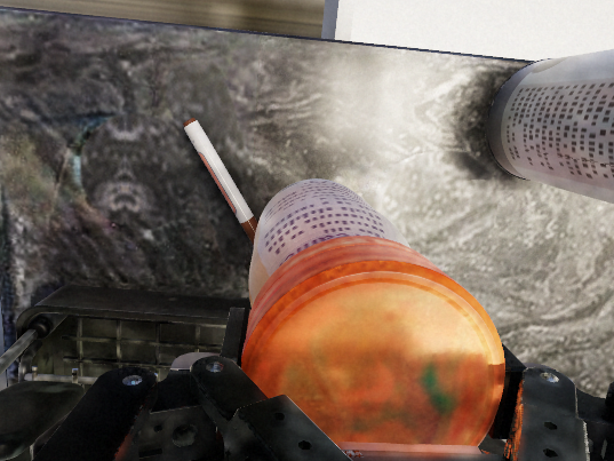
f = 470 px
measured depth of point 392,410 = 12.6 centimeters
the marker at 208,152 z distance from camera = 30.6 centimeters
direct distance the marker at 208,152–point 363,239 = 19.2 centimeters
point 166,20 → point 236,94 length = 88.0 centimeters
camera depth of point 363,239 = 14.0 centimeters
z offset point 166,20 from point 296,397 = 93.7 centimeters
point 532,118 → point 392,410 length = 20.6 centimeters
